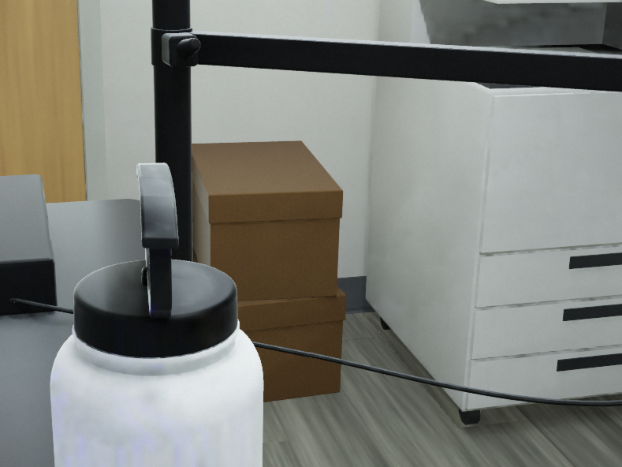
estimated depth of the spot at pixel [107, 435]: 0.40 metres.
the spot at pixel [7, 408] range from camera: 0.80 metres.
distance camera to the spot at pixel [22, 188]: 1.16 metres.
